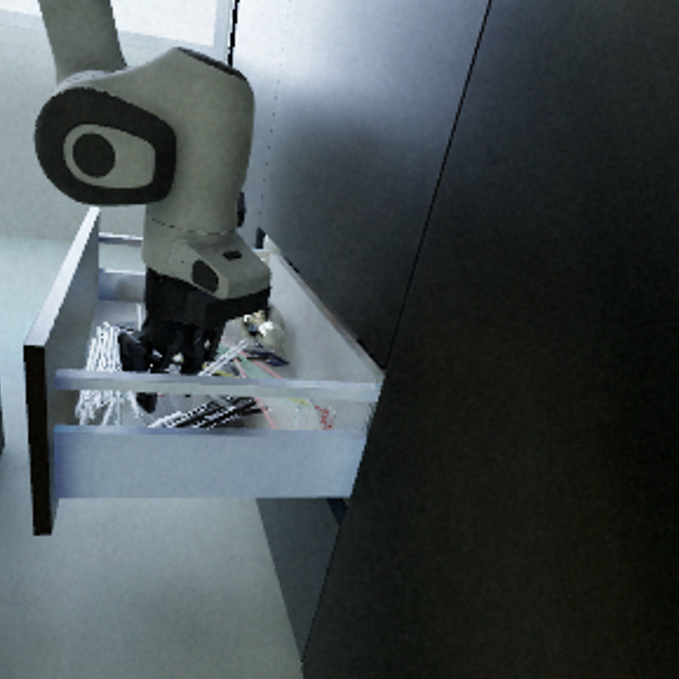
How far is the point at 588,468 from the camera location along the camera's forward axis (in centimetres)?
28.0

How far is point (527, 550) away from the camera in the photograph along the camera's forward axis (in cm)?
30.9

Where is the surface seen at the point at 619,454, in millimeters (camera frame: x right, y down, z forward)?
(122, 58, 266)

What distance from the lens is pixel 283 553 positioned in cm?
71.7

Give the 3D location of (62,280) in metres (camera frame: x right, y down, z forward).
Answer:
(-0.297, -0.055, 0.511)

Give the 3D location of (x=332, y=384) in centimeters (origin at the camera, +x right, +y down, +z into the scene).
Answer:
(-1.5, 5.2, 51.5)

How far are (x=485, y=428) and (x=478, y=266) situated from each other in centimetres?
10.7

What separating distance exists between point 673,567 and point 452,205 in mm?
262

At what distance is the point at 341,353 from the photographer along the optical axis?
630 mm

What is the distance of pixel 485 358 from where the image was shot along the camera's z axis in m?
0.360

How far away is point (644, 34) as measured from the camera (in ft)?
0.928

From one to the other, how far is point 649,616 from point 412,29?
459 millimetres

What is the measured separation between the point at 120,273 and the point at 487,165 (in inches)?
28.50

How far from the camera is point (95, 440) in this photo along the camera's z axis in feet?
1.459

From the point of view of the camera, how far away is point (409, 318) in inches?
17.76

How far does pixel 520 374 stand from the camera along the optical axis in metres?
0.329

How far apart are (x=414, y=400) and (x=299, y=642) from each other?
15.93 inches

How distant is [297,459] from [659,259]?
0.363 metres
